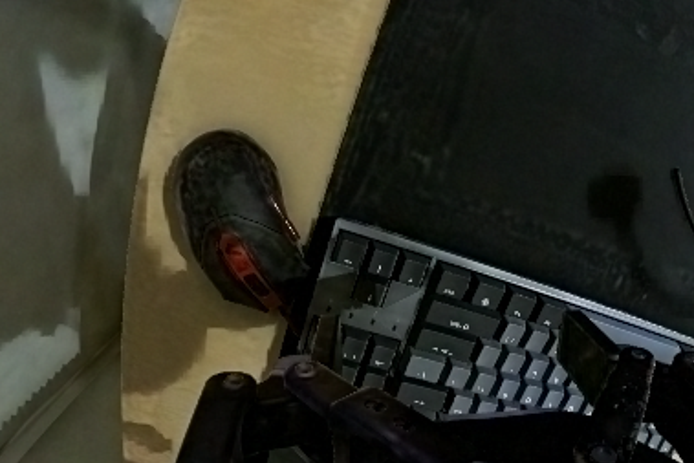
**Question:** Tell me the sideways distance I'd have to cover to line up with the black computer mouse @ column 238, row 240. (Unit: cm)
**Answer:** left: 10.6

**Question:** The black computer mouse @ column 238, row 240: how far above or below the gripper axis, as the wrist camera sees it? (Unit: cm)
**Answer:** up: 1.4

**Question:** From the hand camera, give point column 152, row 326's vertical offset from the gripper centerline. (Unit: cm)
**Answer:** down: 6.1

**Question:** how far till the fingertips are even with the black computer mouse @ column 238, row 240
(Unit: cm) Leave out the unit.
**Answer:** 7.8

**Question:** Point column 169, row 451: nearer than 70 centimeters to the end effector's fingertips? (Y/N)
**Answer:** Y

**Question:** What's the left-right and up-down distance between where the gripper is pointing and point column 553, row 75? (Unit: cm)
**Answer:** right: 8.7, then up: 11.6

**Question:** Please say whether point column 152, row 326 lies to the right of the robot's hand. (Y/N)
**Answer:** N

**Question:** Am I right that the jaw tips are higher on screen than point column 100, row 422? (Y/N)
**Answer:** Y

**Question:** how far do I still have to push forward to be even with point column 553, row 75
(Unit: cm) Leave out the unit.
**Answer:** 11.5

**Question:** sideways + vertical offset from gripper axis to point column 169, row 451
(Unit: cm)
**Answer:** left: 21.0, then down: 18.6

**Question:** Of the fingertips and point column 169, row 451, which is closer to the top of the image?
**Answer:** the fingertips

